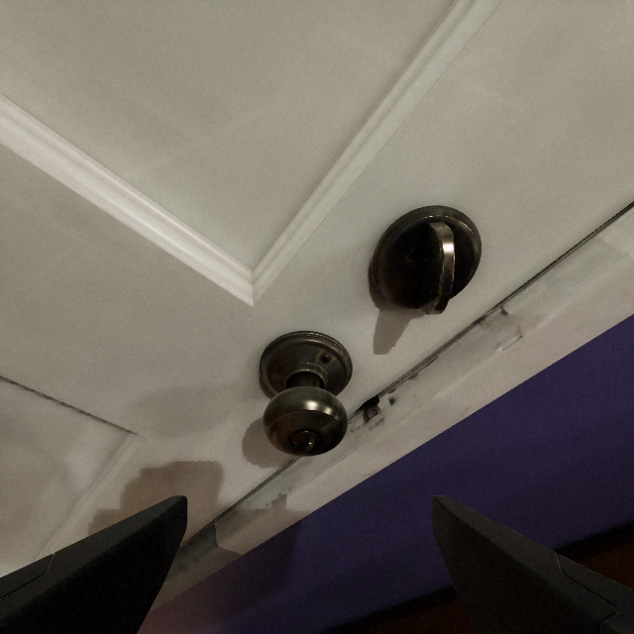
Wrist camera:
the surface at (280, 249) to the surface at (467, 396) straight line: 164 mm
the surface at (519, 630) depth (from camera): 55 mm
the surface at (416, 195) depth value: 158 mm
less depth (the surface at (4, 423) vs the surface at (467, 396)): The surface at (467, 396)
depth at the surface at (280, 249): 185 mm
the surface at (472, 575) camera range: 69 mm
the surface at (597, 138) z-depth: 143 mm
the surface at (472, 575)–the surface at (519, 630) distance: 14 mm
